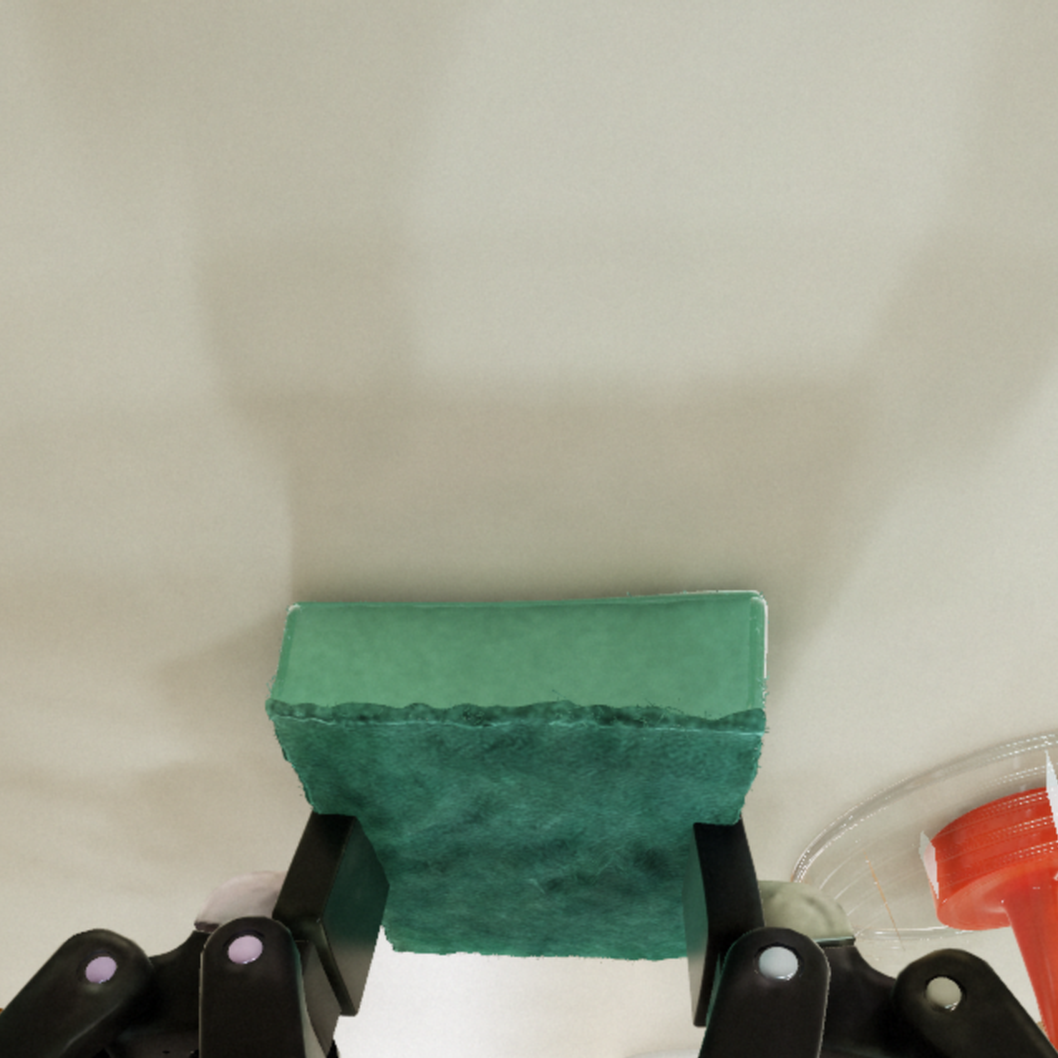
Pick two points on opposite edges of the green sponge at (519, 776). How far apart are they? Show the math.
True size ≈ 5.9 cm
Edges: (298, 776), (756, 776)
Size in pixels = 756 − 298 = 458 px
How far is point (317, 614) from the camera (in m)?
0.103
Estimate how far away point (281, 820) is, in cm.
15.2
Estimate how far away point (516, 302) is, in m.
0.073
